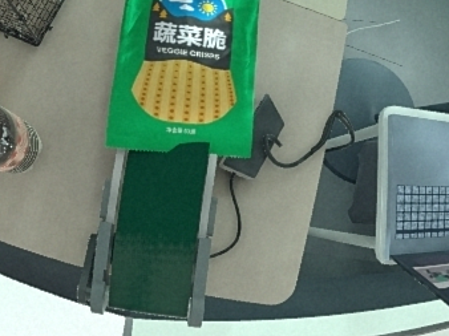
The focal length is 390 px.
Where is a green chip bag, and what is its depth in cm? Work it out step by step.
Location: (198, 51)
Edge pixels: (117, 52), (256, 63)
Size in the image = √((256 − 117)² + (63 − 52)²) = 139 px
Physical size ≈ 14.5 cm
Distance from the camera = focal length × physical size / size in the image = 390 × 14.5 / 139 = 40.7 cm
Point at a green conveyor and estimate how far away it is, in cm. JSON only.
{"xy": [169, 227], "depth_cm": 36.4}
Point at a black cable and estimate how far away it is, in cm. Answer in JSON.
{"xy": [350, 128], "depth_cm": 54.4}
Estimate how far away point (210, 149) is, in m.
0.394
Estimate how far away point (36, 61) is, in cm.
42.0
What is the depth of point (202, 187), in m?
0.382
